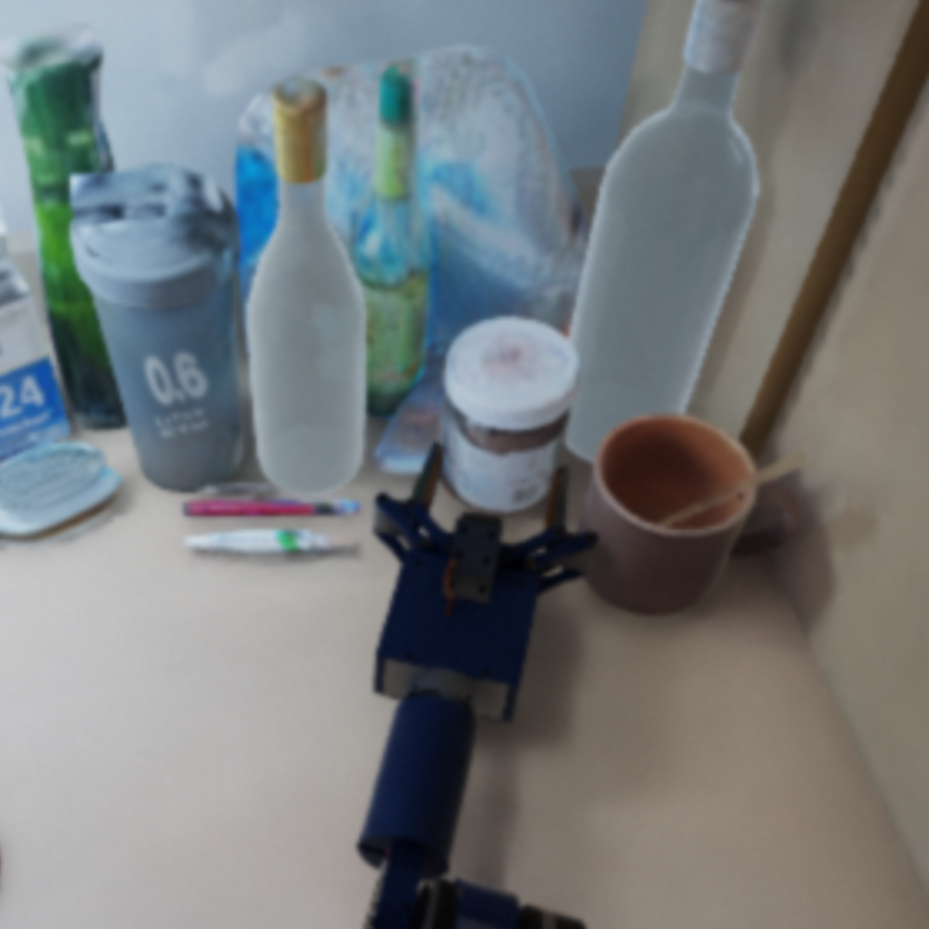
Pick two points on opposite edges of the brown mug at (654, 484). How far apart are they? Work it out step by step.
True size ≈ 11.2 cm
Endpoints: (616, 428), (718, 578)
Size in the image = √((718 - 616)² + (578 - 428)²) = 181 px
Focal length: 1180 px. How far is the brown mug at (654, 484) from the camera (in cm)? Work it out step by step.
Depth = focal length · true size / size in the image = 1180 · 11.2 / 181 = 73.0 cm
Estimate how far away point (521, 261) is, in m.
0.794
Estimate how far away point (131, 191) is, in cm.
65.1
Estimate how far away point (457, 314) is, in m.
0.832
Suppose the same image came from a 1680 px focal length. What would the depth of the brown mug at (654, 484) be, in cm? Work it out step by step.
Depth = focal length · true size / size in the image = 1680 · 11.2 / 181 = 104.0 cm
